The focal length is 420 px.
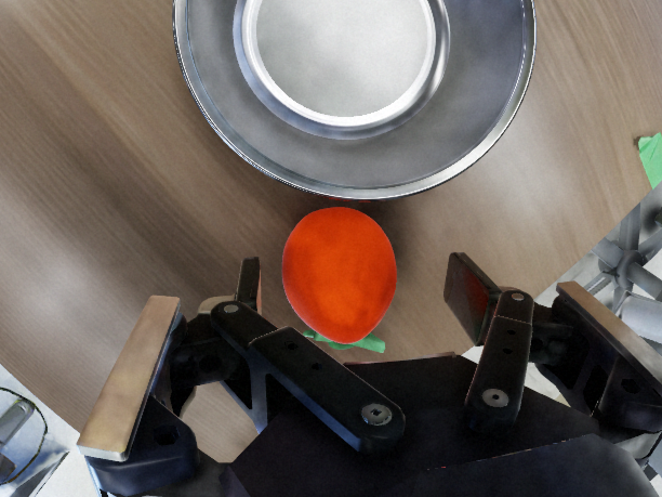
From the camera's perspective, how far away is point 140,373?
0.081 meters

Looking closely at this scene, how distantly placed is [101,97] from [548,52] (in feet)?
0.677

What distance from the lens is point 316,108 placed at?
0.551 ft

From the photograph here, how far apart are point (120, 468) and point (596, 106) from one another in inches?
9.49

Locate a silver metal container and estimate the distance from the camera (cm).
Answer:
[396, 18], 15.8 cm

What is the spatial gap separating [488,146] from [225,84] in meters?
0.094

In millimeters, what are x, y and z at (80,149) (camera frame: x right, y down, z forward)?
(-110, -44, 161)

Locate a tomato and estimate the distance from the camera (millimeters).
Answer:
(326, 285), 152 millimeters

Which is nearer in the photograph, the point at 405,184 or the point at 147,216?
the point at 405,184

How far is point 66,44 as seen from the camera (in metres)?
0.142

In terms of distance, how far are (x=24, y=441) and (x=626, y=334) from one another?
5.509 feet

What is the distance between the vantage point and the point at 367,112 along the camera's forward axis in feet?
0.562

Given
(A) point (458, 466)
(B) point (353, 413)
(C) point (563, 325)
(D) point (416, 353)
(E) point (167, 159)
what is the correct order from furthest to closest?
(D) point (416, 353) → (E) point (167, 159) → (C) point (563, 325) → (B) point (353, 413) → (A) point (458, 466)

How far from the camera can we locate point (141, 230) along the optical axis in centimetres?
17.8

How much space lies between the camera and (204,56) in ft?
0.410

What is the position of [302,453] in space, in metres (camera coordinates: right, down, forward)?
(-0.005, 0.039, 0.074)

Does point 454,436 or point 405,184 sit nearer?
point 454,436

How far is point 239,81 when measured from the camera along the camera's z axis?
0.504 feet

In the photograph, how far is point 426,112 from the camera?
16.8cm
